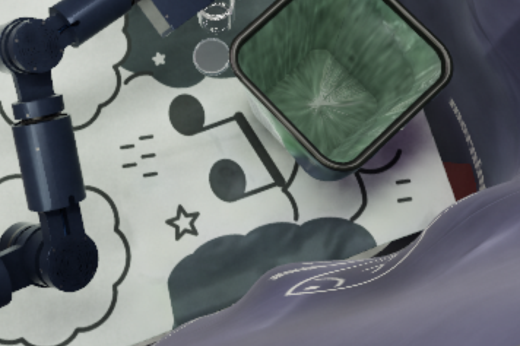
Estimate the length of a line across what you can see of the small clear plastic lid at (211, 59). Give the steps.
Actual size ≈ 6.3 cm
Opposite edges: (211, 38), (211, 75)
Size in the image = 75 - 38 = 37 px
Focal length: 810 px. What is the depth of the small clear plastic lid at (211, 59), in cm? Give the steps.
Distance from the camera = focal length × actual size / size in the image = 810 × 6.3 / 37 = 137.9 cm
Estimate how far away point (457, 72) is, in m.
1.188
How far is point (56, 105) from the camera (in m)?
0.972
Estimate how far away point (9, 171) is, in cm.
130.0
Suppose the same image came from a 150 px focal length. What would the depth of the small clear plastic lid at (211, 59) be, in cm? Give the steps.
Distance from the camera = focal length × actual size / size in the image = 150 × 6.3 / 37 = 25.5 cm
